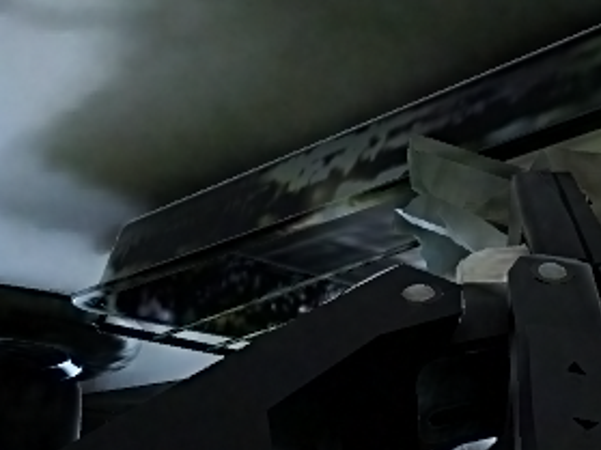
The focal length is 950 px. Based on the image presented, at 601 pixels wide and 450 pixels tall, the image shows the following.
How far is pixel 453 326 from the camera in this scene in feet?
0.380

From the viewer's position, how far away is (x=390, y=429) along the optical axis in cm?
12.4

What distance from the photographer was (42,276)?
1.216ft

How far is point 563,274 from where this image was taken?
12.2 cm

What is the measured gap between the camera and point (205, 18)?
7.61 inches

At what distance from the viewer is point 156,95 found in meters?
0.226

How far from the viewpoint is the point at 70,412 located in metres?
0.477

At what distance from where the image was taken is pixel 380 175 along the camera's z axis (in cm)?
21.7
